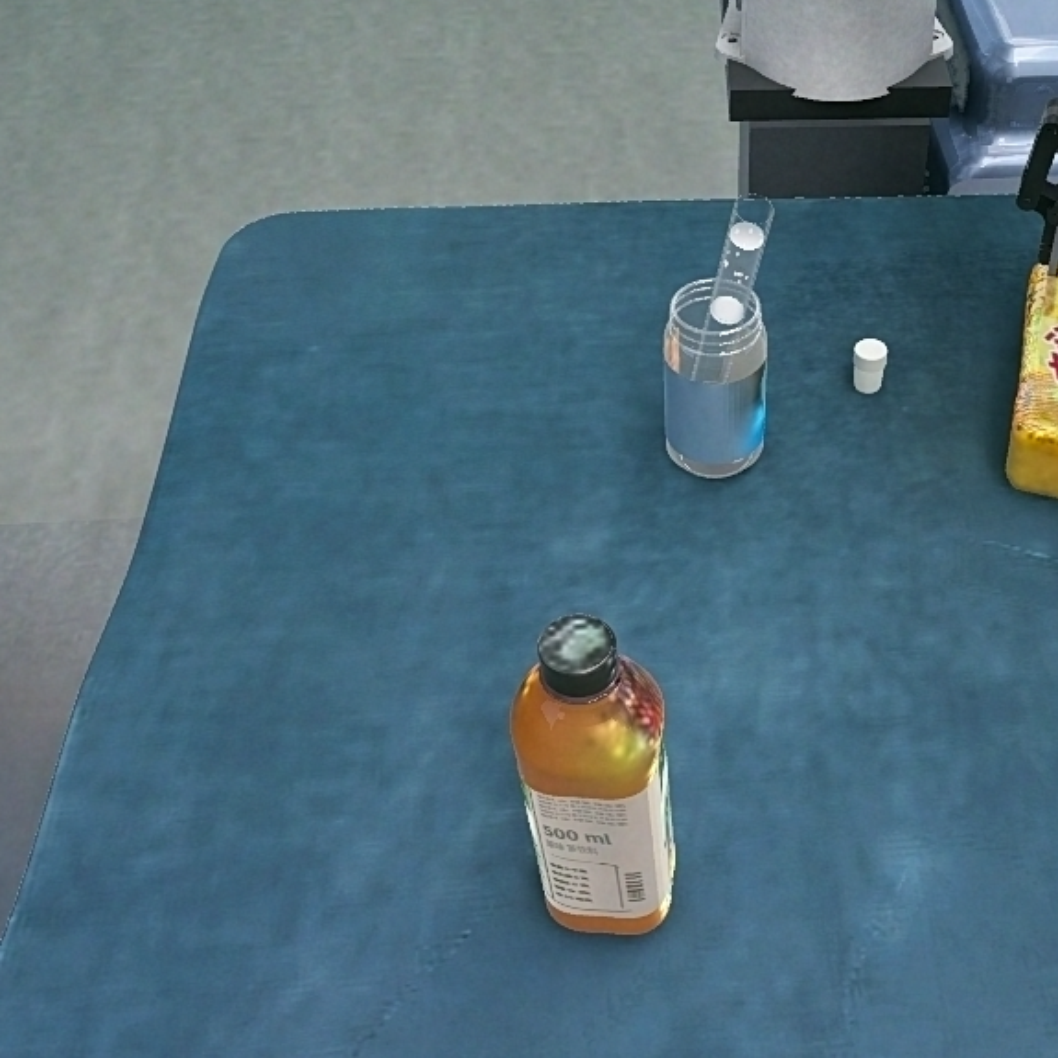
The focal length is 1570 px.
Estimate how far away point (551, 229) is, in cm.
111.5
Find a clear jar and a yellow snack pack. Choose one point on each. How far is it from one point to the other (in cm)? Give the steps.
Clear jar: pixel (711, 372), depth ≈ 87.0 cm
Yellow snack pack: pixel (1055, 365), depth ≈ 93.1 cm
Difference across the image ≈ 20.4 cm
Depth difference = 93.1 - 87.0 = 6.1 cm
Total distance = √(difference across the image² + depth difference²) = √(20.4² + 6.1²) = 21.3 cm
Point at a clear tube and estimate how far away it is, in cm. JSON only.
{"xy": [742, 253], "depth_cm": 80.0}
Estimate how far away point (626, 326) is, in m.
1.040
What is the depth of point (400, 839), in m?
0.766
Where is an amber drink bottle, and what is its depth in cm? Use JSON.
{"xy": [598, 869], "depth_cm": 67.9}
